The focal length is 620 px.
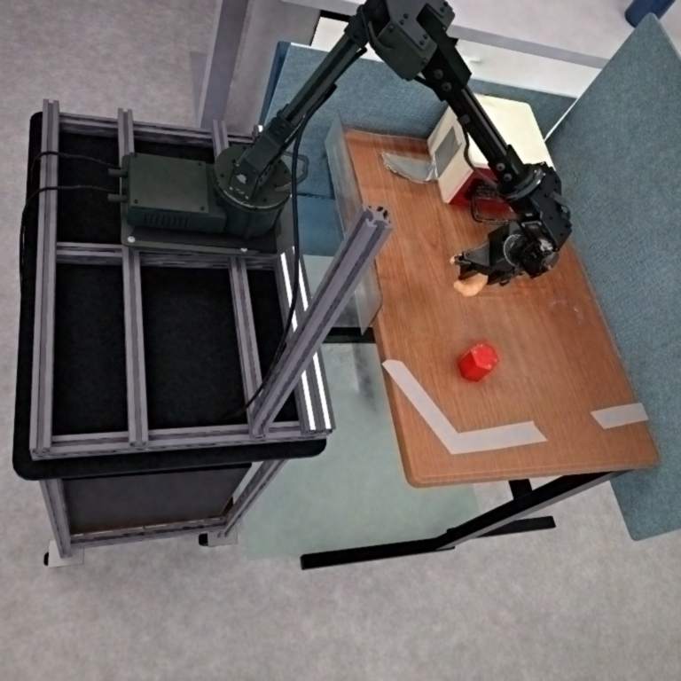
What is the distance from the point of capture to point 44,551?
46.67 inches

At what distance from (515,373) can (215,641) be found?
0.803 m

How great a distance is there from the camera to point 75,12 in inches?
75.35

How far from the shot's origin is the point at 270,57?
1.556 meters

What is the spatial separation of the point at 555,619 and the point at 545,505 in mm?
527

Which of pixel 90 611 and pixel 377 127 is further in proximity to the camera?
pixel 90 611

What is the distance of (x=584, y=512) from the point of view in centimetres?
163.2

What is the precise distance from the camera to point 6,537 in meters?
1.175

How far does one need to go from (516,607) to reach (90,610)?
3.067 ft

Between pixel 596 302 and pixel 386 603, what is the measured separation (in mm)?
789

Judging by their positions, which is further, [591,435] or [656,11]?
[656,11]

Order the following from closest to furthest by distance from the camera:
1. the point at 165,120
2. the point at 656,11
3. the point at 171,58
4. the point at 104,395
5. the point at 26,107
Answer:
the point at 104,395
the point at 656,11
the point at 26,107
the point at 165,120
the point at 171,58

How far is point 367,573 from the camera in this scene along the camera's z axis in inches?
53.83

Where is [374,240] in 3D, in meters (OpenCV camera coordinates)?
(0.024, -0.070, 0.430)

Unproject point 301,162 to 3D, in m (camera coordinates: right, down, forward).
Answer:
(-0.071, -0.319, 1.103)

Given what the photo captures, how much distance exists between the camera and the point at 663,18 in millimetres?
1561

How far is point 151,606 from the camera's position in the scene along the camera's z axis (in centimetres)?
119.8
